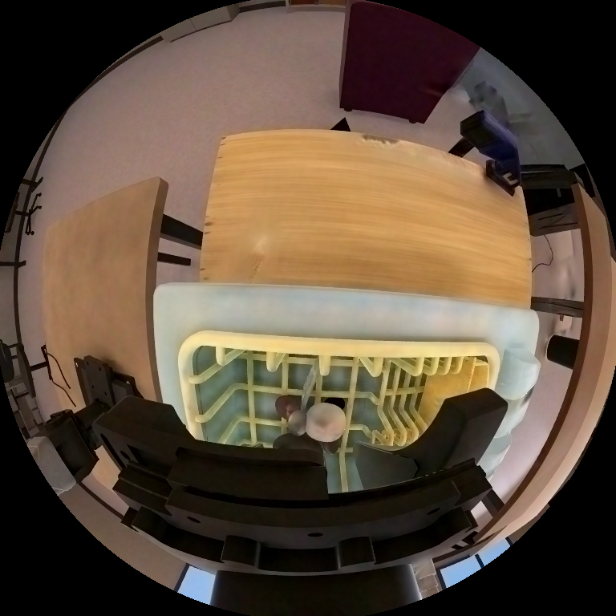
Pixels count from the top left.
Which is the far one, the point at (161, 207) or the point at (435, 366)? point at (161, 207)
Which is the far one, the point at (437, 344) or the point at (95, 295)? point at (95, 295)
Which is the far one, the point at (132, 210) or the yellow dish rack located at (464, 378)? point at (132, 210)
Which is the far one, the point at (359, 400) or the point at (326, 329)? point at (359, 400)
